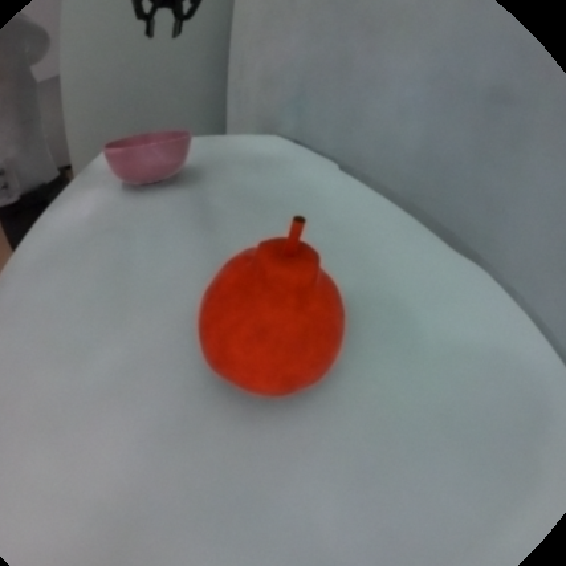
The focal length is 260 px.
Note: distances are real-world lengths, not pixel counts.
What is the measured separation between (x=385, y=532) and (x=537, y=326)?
310 mm

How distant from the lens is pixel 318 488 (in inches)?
3.75

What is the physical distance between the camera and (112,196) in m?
0.314

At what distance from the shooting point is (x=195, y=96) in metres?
1.394

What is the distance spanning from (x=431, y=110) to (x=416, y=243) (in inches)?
8.88

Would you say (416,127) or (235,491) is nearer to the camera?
(235,491)

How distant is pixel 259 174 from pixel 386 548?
48.2 centimetres

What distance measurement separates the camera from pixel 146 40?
38.22 inches

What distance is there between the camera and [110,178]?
382mm

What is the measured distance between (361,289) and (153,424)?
0.183m

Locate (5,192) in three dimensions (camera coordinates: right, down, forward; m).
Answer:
(-0.530, -0.187, 0.264)

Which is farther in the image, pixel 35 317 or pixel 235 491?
pixel 35 317

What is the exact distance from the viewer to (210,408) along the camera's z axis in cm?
12.1

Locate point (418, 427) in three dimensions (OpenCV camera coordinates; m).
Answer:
(0.083, 0.085, 0.123)

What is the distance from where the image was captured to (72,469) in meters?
0.074

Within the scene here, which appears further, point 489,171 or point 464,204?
point 464,204

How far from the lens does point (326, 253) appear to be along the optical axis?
0.812 ft
